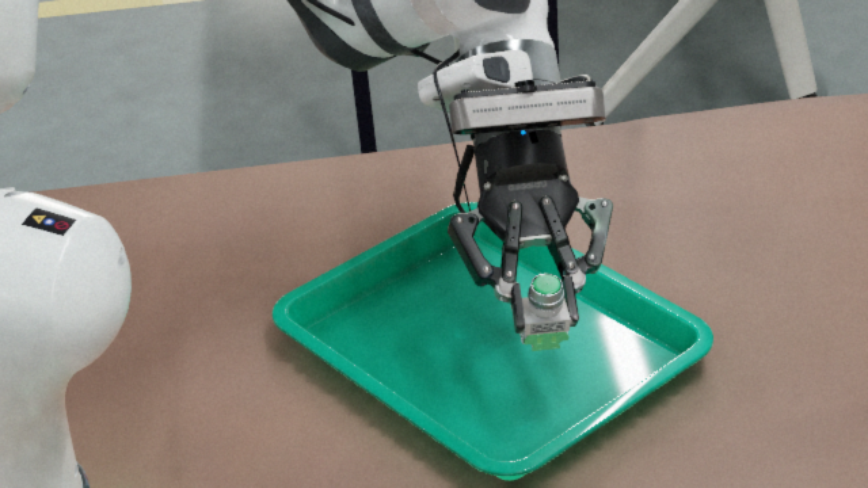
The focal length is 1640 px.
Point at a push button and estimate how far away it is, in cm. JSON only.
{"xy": [539, 311], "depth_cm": 130.5}
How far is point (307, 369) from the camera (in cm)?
146.2
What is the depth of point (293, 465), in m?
1.358
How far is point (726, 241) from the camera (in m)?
1.578
